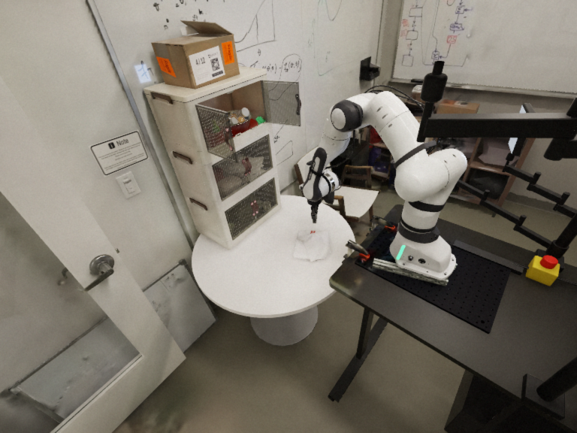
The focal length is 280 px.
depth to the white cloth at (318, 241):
1.5 metres
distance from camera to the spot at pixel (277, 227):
1.7 metres
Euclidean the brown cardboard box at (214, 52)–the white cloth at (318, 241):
1.0 metres
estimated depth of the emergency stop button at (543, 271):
0.9 metres
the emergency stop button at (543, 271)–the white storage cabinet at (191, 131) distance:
1.4 metres
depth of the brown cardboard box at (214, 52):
1.1 metres
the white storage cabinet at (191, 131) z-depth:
1.1 metres
